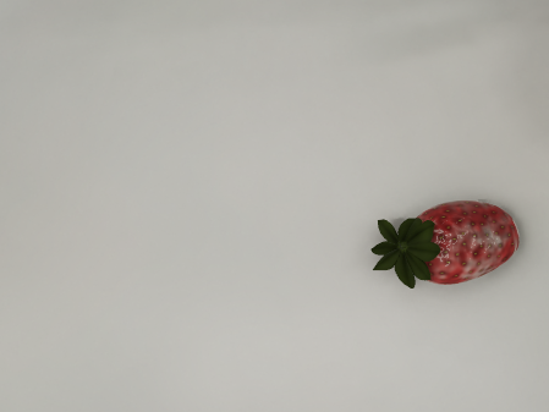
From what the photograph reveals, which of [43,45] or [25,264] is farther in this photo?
[43,45]

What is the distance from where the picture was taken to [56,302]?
356 millimetres

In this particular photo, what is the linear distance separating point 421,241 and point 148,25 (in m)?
0.30

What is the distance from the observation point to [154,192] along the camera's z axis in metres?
0.34

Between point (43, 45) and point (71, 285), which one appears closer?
point (71, 285)

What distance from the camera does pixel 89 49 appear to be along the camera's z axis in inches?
15.70

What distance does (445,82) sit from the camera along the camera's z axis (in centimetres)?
26.0

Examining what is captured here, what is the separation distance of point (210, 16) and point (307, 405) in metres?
0.29

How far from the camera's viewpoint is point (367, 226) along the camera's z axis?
26.5 cm

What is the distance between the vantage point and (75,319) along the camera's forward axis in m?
0.35

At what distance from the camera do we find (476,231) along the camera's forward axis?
21.5 cm

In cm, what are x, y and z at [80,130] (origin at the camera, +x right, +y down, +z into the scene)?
(-16.3, -6.5, 38.3)

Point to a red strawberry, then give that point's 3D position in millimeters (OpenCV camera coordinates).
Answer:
(446, 226), at (89, 11, 216)

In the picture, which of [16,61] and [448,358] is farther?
[16,61]

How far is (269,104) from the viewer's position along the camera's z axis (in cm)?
31.1

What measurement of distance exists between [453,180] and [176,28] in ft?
0.83

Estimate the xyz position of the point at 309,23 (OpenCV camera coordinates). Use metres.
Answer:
(0.027, -0.133, 0.309)

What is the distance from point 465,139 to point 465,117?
0.01m
